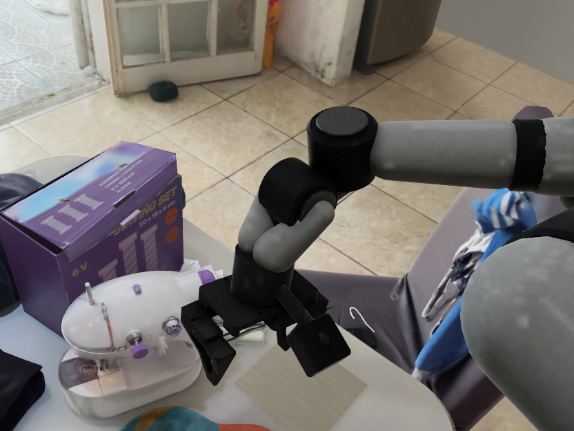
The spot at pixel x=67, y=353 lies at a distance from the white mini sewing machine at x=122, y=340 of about 5.1 inches.
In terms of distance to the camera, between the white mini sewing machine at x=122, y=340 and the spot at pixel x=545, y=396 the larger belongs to the white mini sewing machine at x=122, y=340.
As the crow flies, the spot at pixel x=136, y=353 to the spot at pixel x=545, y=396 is 19.0 inches.
